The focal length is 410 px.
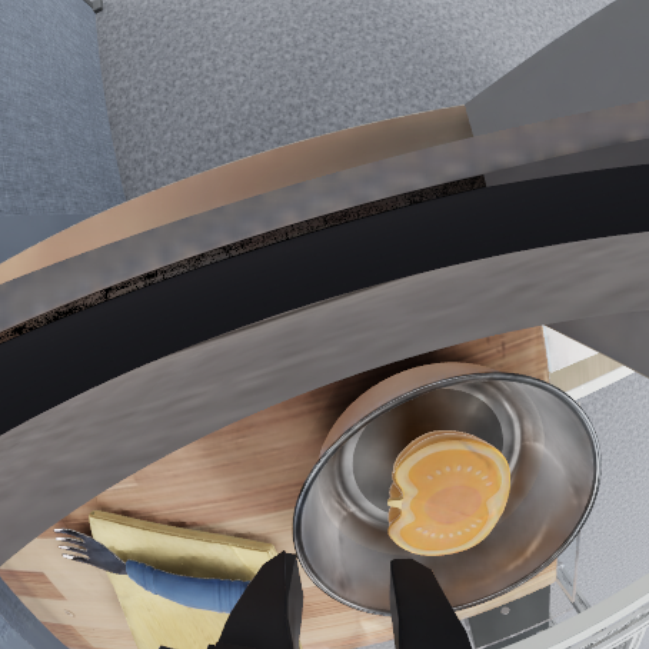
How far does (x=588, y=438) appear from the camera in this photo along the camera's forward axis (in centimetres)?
12.4

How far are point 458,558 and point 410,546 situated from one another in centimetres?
3.9

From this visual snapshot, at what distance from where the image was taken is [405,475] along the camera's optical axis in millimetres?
140

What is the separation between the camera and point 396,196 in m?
0.146

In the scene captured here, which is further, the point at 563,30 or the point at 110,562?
the point at 563,30

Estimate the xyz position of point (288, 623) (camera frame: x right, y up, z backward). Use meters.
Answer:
(-0.012, -0.078, -0.087)

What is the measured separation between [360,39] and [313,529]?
0.794 meters

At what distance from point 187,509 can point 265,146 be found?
0.660 m

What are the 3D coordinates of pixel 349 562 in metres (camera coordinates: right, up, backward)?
(0.008, -0.104, -0.157)

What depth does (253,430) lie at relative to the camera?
0.169 m

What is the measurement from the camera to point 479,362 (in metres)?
0.163

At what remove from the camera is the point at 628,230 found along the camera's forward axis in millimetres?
13

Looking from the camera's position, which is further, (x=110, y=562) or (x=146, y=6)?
(x=146, y=6)

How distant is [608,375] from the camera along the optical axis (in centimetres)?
29.5

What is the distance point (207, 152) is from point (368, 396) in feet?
2.265

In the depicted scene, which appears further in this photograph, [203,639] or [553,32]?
[553,32]

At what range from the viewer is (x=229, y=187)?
144 mm
